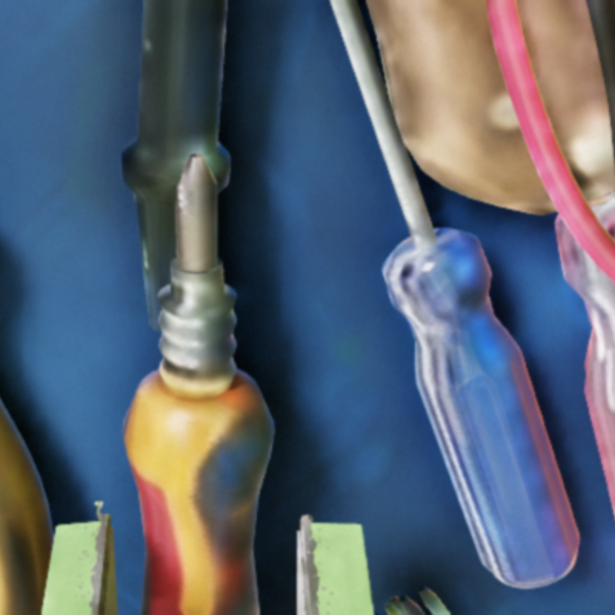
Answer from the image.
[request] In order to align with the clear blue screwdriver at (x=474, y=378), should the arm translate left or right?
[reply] Confirmed: right.
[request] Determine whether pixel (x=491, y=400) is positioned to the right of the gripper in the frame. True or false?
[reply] True
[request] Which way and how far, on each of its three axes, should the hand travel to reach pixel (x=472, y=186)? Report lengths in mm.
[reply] Should be 34 millimetres to the right, 57 millimetres up and 9 millimetres forward.
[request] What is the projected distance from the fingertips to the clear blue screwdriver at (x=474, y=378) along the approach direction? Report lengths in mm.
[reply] Looks like 8 millimetres.
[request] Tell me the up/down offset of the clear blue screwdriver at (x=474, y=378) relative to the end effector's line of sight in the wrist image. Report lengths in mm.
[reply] Should be 29 millimetres up.
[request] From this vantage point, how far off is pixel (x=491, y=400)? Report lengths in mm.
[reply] Maybe 153 millimetres.
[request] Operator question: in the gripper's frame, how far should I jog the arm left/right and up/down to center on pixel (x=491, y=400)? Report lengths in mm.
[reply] The in-plane displacement from the gripper axis to pixel (x=491, y=400) amounts to 40 millimetres to the right and 26 millimetres up.
